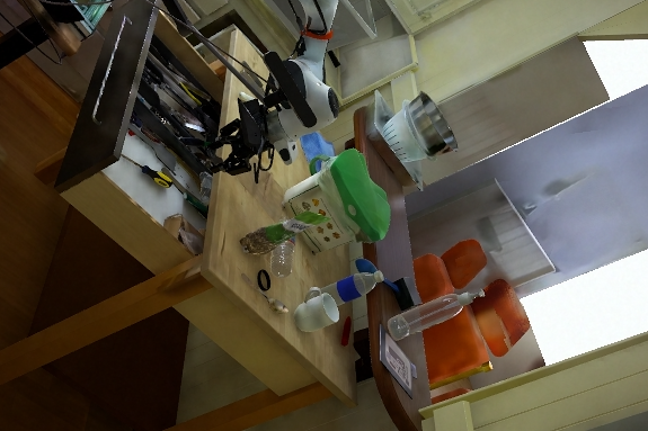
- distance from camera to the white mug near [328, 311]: 214 centimeters
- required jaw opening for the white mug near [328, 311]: 12 centimeters
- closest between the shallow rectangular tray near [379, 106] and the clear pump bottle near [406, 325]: the clear pump bottle
